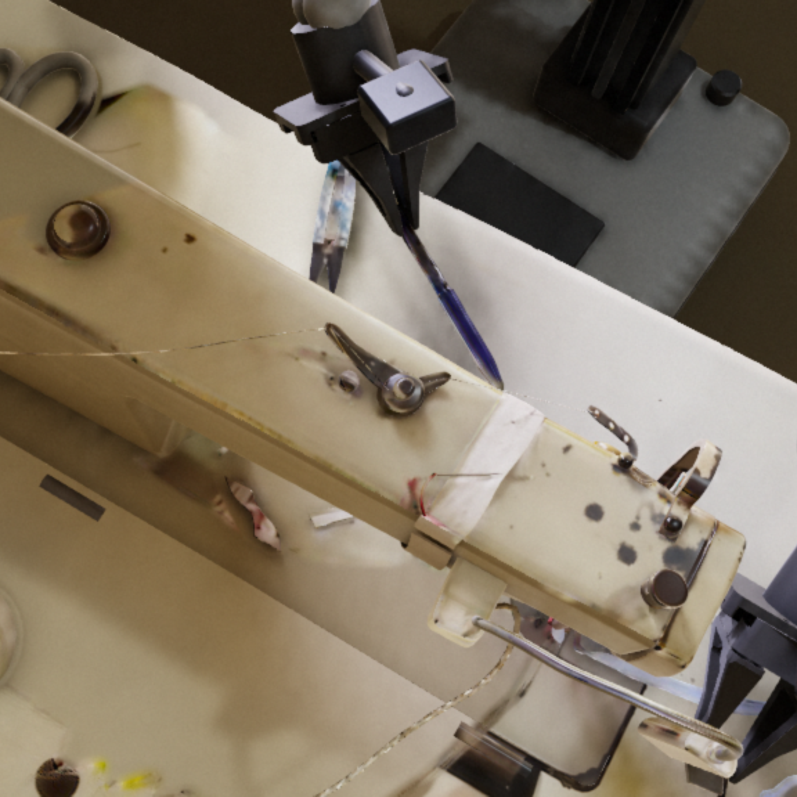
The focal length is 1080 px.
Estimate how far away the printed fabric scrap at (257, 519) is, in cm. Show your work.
Real span ~ 5.5 cm
Opposite edges: (230, 478), (277, 550)
Apparent span = sqrt((277 - 230)**2 + (550 - 478)**2) = 86 px
Distance = focal length * real span / apparent span = 1080 * 5.5 / 86 = 69.1 cm
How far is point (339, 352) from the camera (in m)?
0.50
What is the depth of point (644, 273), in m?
1.37
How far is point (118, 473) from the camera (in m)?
0.71
